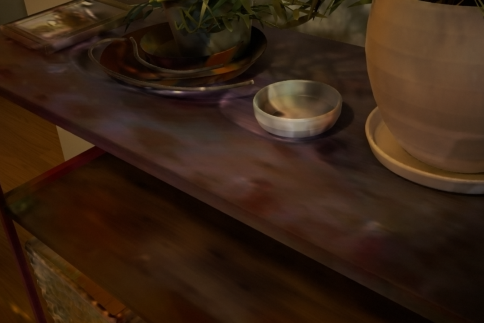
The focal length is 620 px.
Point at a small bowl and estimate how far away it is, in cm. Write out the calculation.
Position in the image: (286, 98)
Opposite edges: (253, 109), (341, 109)
Size in pixels = 341 - 253 = 88 px
Real size ~ 8.7 cm
Depth = focal length * real size / size in pixels = 620 * 8.7 / 88 = 61.3 cm
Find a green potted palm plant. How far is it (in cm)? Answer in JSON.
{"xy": [278, 7], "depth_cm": 57.1}
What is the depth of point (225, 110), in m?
0.693
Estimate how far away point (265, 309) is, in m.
0.846
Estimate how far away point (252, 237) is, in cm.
97.3
